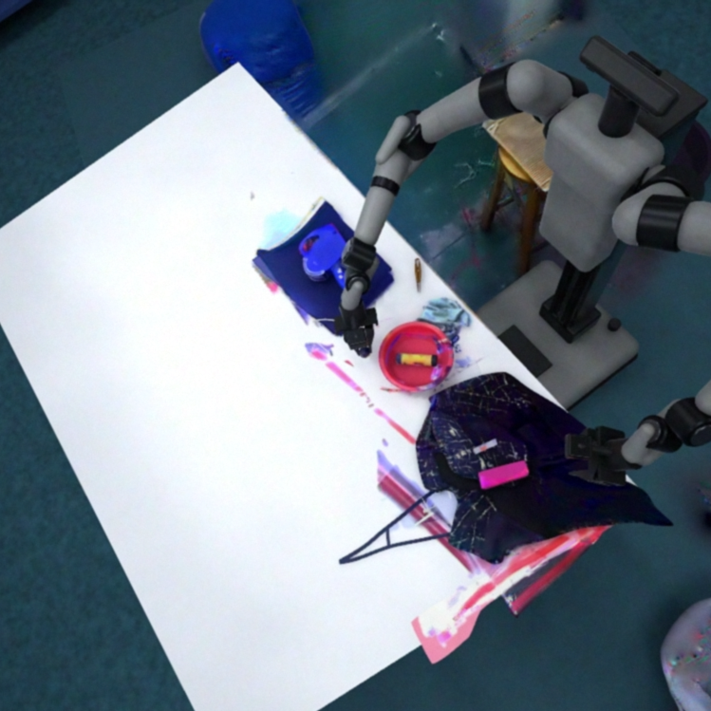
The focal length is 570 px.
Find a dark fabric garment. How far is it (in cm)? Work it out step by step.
Location: (489, 405)
Edge pixels: (470, 378), (508, 551)
Apparent span = √((508 − 470)² + (551 − 378)²) = 177 px
Physical span ≈ 40.8 cm
Depth = focal length × physical span ÷ apparent span = 570 × 40.8 ÷ 177 = 131.4 cm
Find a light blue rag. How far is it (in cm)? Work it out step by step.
Location: (442, 308)
Edge pixels: (425, 307), (468, 323)
Apparent span = √((468 − 425)² + (323 − 307)²) = 46 px
Physical span ≈ 11.8 cm
Depth = focal length × physical span ÷ apparent span = 570 × 11.8 ÷ 46 = 146.2 cm
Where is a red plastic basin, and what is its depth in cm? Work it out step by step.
Location: (412, 338)
Edge pixels: (378, 356), (453, 356)
Apparent span = 453 − 378 = 75 px
Physical span ≈ 18.3 cm
Depth = focal length × physical span ÷ apparent span = 570 × 18.3 ÷ 75 = 139.1 cm
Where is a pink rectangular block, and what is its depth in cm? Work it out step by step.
Location: (495, 478)
Edge pixels: (480, 481), (526, 467)
Apparent span = √((526 − 480)² + (481 − 467)²) = 48 px
Physical span ≈ 10.9 cm
Depth = focal length × physical span ÷ apparent span = 570 × 10.9 ÷ 48 = 129.4 cm
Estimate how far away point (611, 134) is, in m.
1.014
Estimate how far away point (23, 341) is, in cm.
170.2
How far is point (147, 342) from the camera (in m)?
1.626
